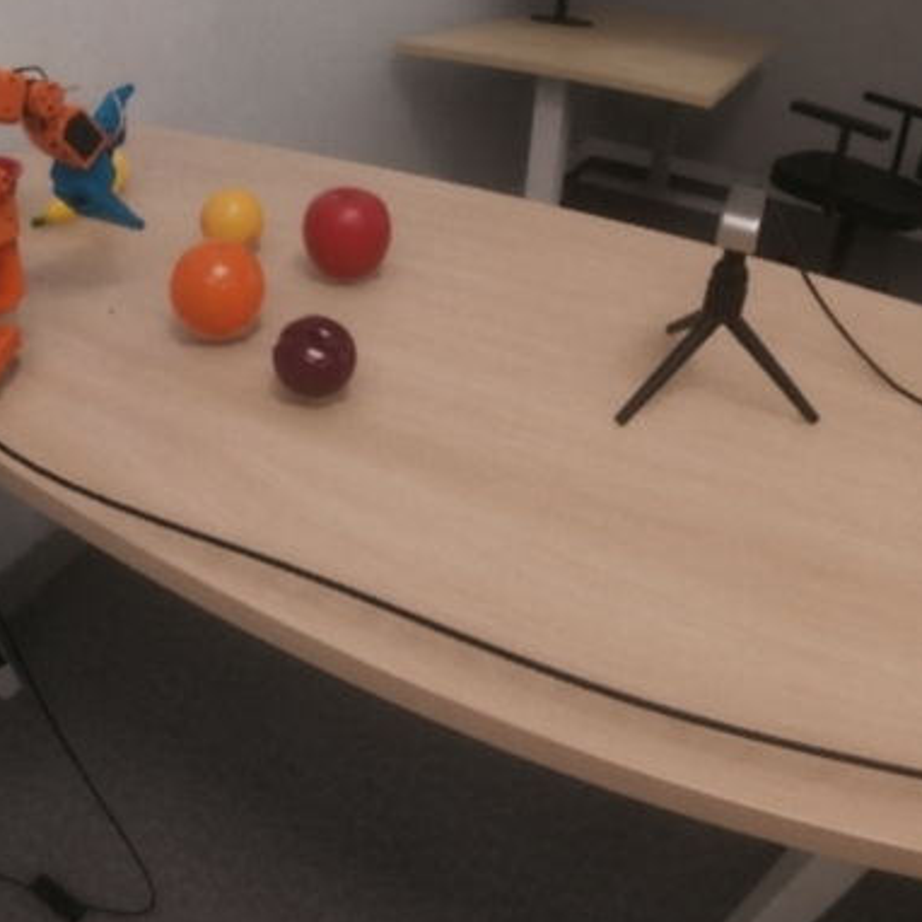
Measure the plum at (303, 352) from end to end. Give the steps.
Actual size ~ 5.4 cm
Endpoints: (277, 339), (352, 376)
Size in pixels = sqrt((352 - 277)**2 + (376 - 339)**2) = 84 px
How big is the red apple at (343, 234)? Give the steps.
Actual size ~ 7.3 cm
Endpoints: (302, 234), (390, 234)
Size in pixels = 390 - 302 = 88 px
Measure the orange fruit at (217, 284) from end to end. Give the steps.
Actual size ~ 7.0 cm
Endpoints: (217, 239), (217, 337)
Size in pixels = 337 - 239 = 98 px
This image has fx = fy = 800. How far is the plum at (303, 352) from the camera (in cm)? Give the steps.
Distance = focal length * actual size / size in pixels = 800 * 5.4 / 84 = 51.4 cm
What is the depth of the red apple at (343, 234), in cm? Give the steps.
Distance = focal length * actual size / size in pixels = 800 * 7.3 / 88 = 66.4 cm
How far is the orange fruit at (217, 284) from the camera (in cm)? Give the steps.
Distance = focal length * actual size / size in pixels = 800 * 7.0 / 98 = 57.1 cm
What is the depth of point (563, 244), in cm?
77.7
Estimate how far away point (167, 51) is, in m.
1.179
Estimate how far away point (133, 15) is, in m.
1.080
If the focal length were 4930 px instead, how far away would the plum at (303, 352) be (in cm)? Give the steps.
Distance = focal length * actual size / size in pixels = 4930 * 5.4 / 84 = 316.9 cm
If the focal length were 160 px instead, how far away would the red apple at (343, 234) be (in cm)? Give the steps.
Distance = focal length * actual size / size in pixels = 160 * 7.3 / 88 = 13.3 cm
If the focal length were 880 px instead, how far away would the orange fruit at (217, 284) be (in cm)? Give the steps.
Distance = focal length * actual size / size in pixels = 880 * 7.0 / 98 = 62.9 cm
